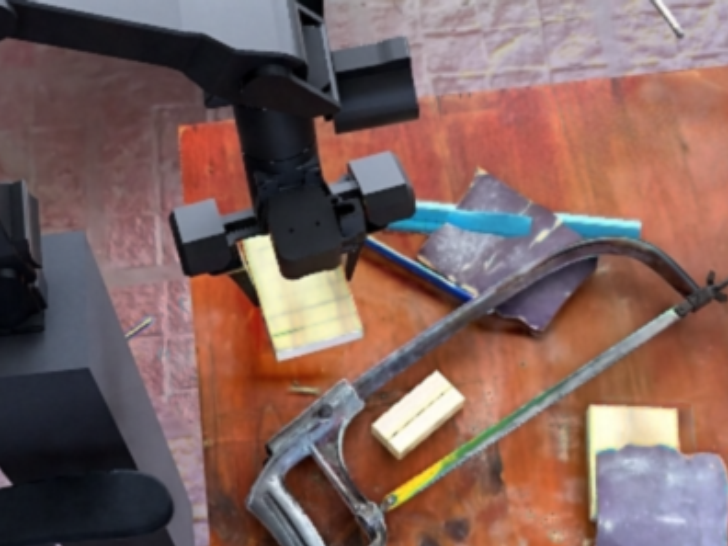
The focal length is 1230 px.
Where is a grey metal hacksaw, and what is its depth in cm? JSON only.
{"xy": [269, 493], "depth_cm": 99.6}
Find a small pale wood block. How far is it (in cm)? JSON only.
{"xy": [392, 431], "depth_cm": 101.6}
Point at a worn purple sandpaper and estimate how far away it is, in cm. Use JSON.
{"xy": [504, 256], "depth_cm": 108.7}
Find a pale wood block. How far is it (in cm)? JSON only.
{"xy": [646, 423], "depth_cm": 100.3}
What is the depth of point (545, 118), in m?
1.142
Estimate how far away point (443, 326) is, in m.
1.043
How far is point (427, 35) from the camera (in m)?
2.221
